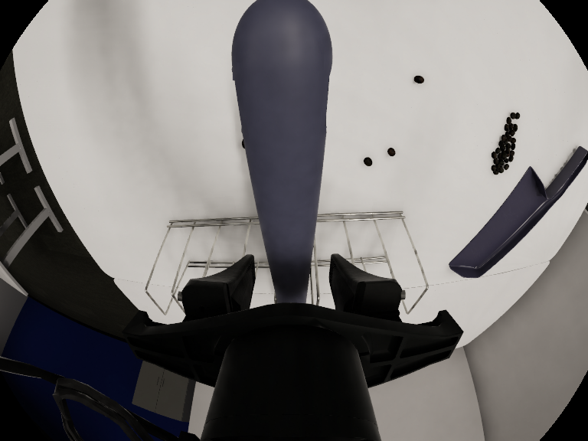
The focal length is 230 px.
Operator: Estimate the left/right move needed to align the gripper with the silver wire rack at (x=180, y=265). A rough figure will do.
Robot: 12 centimeters left
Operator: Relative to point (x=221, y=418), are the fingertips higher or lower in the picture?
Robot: higher
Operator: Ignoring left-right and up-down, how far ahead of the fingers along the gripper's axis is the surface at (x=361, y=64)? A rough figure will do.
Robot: 4 centimeters
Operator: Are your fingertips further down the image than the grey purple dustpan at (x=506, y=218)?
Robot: yes
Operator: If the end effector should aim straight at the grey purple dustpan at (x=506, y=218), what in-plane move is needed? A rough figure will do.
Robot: 35 centimeters right; 1 centimeter up
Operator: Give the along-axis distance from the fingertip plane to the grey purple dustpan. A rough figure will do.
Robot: 10 centimeters
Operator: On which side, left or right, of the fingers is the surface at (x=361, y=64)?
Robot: right
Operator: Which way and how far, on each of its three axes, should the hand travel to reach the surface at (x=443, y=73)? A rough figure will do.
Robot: 14 centimeters right; 17 centimeters up; 4 centimeters forward
